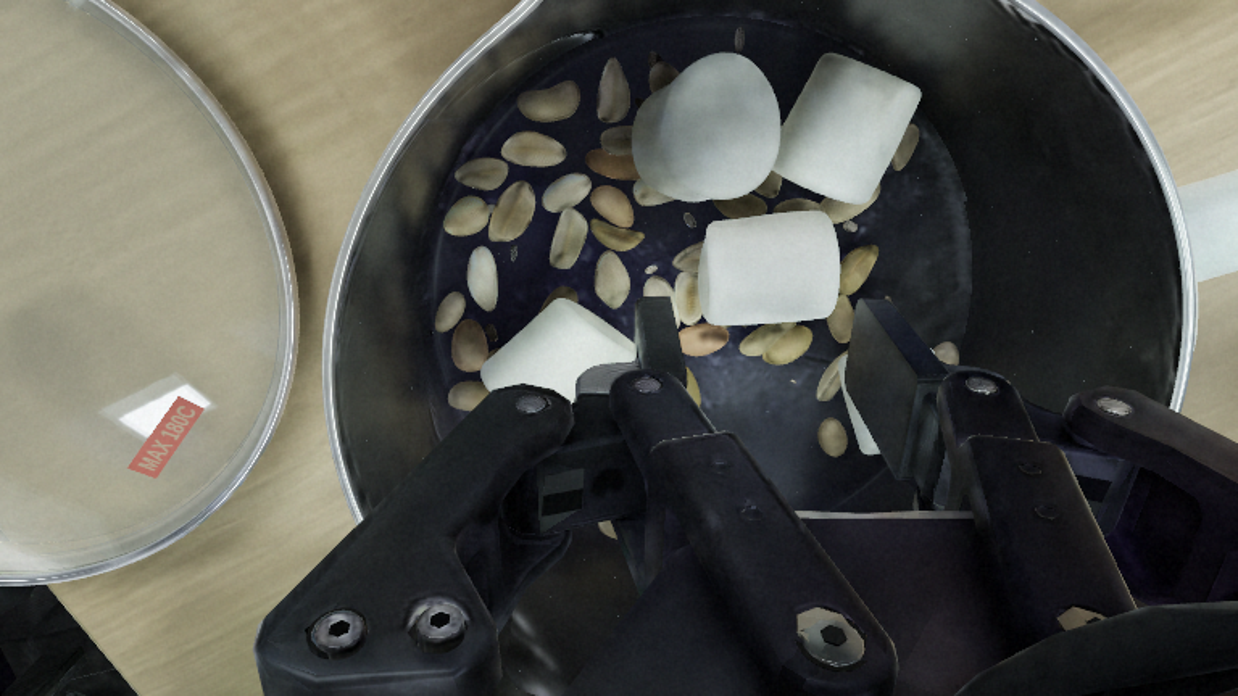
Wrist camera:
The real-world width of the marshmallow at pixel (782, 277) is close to 0.036 m.
